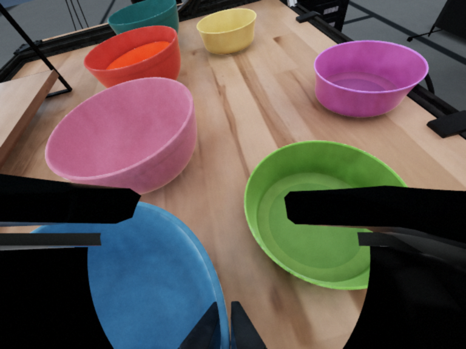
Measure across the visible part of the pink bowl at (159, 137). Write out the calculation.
True size ~ 14.9 cm
Edges: (61, 120), (195, 143)
Size in the image = sqrt((195 - 61)**2 + (143 - 120)**2) = 136 px
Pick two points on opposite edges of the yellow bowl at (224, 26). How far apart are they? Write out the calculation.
True size ~ 10.2 cm
Edges: (202, 38), (254, 25)
Size in the image = sqrt((254 - 202)**2 + (38 - 25)**2) = 54 px
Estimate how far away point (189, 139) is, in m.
0.191
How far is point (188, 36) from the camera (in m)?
0.493
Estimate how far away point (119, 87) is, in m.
0.241
